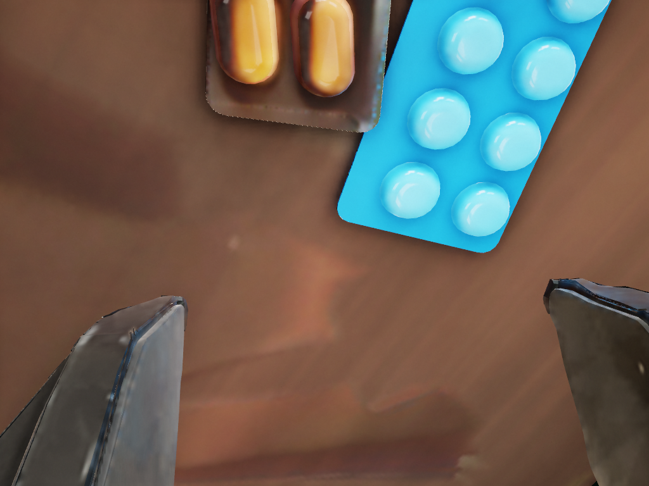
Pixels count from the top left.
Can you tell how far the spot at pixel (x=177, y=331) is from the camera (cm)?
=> 10.0 centimetres.
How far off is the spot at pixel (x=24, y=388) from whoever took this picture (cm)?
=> 17.0 centimetres.
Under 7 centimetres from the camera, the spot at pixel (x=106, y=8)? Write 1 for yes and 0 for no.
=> 0
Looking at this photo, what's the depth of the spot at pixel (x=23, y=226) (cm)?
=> 15.1 centimetres.
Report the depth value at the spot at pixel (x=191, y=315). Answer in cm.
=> 16.8 centimetres.
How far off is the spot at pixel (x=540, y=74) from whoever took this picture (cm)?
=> 14.6 centimetres.
